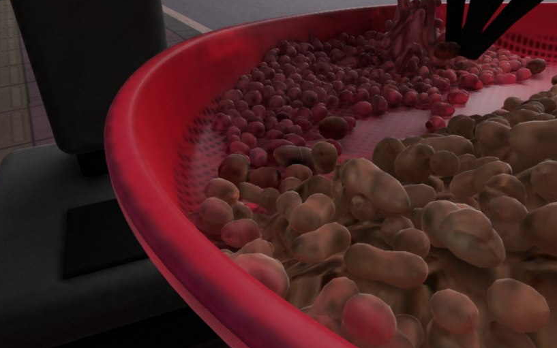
Q1. When you look at this photo, can you tell me which of the two, the spot at <71, 141> or the spot at <505, 317>, is positioned farther away from the camera that took it?
A1. The spot at <71, 141> is further.

Q2. When you look at this photo, can you tell me which of the two, the spot at <41, 325> or the spot at <303, 135>, is positioned farther away from the camera that took it?
A2. The spot at <41, 325> is further.

Q3. When you look at this photo, can you tell me which of the two, the spot at <228, 296> or the spot at <510, 210>, is positioned farther away from the camera that took it?
A3. The spot at <510, 210> is further.

Q4. In the actual world, the spot at <41, 325> is how far from the spot at <214, 287>?
A4. Looks like 0.514 meters.

